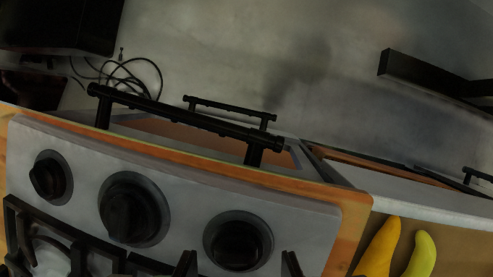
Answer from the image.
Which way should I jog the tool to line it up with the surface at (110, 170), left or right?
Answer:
left
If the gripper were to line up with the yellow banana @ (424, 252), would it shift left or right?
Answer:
right
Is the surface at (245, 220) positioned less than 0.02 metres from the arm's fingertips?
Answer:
nope
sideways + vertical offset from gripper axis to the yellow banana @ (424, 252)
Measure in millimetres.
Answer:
right by 199 / down by 60
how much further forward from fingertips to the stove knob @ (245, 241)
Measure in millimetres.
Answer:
22
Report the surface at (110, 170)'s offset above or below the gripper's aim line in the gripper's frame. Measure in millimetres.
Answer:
up by 46
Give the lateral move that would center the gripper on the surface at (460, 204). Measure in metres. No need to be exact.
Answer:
right by 0.24
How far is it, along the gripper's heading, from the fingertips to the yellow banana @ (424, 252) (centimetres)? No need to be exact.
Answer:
10
